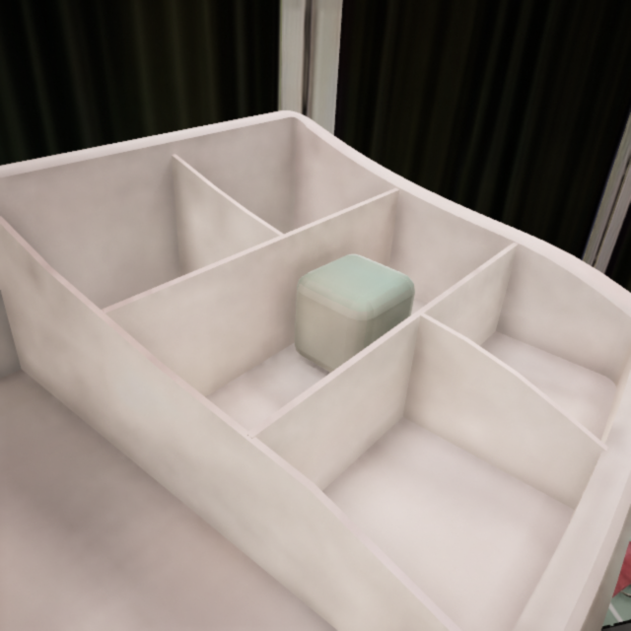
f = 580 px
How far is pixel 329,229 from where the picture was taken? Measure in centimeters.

17.5 centimetres

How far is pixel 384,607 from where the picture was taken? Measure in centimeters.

9.2 centimetres

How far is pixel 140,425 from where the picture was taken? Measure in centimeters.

12.6 centimetres

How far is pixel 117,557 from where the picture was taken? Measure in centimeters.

11.5 centimetres

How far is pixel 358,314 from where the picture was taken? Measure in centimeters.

15.2 centimetres

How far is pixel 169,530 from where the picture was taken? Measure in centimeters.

12.1 centimetres

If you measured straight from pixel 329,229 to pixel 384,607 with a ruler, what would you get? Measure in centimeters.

11.0 centimetres

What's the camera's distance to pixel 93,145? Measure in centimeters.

58.0 centimetres

